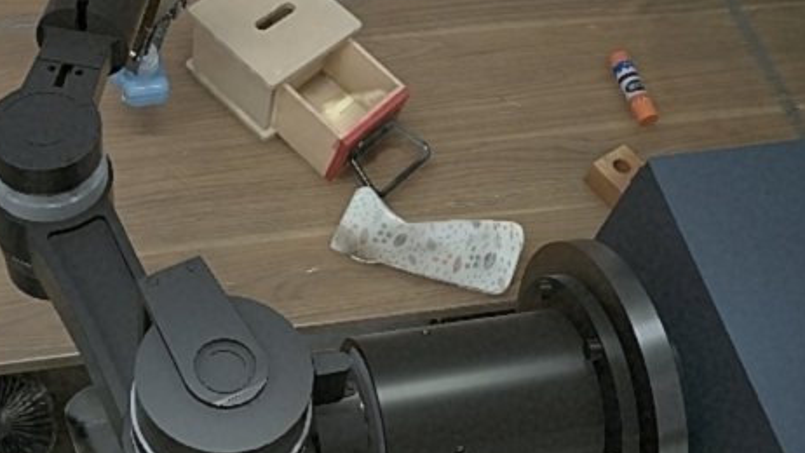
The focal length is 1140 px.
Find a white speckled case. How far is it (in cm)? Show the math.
Location: (488, 263)
Endpoints: (341, 219), (517, 261)
Size in the image = √((517 - 341)² + (261 - 219)²) = 181 px
Physical size ≈ 20.1 cm
Distance from the camera = focal length · physical size / size in the image = 1140 · 20.1 / 181 = 126.6 cm
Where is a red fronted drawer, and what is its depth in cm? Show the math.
Location: (358, 103)
Endpoints: (312, 165), (395, 78)
Size in the image = √((395 - 312)² + (165 - 78)²) = 120 px
Physical size ≈ 14.1 cm
Distance from the camera = focal length · physical size / size in the image = 1140 · 14.1 / 120 = 133.9 cm
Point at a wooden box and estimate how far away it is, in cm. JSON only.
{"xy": [288, 32], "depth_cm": 133.6}
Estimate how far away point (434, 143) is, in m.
1.401
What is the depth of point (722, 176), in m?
0.607
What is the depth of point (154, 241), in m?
1.287
